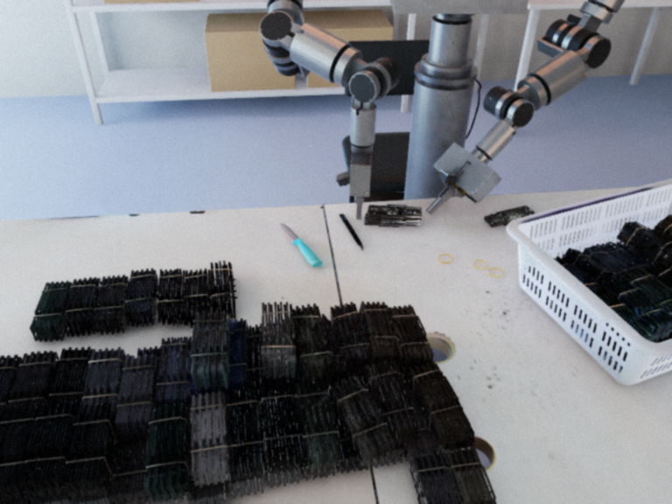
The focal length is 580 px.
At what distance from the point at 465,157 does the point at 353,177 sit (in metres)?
0.288

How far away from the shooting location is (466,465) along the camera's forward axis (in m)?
0.807

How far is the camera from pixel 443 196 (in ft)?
4.378

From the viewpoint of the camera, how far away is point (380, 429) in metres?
0.816

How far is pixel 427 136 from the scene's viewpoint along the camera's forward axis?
5.235 feet

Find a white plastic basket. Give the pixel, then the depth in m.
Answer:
(635, 370), 0.938 m

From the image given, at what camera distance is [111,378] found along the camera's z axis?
2.841 feet

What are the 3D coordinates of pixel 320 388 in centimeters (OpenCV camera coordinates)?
(-2.3, 20.2, 86.1)

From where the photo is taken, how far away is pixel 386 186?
206.3 cm

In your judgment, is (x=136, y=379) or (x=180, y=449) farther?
(x=136, y=379)

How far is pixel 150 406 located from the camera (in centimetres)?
84.4

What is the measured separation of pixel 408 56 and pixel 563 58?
36.70 inches

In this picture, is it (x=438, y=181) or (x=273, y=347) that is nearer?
(x=273, y=347)

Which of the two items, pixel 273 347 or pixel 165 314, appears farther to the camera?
pixel 165 314

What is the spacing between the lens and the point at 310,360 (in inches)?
33.79

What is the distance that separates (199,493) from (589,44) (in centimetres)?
124.3

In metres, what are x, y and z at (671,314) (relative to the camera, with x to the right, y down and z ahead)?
(0.563, 0.105, 0.975)

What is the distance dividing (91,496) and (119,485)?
1.43 inches
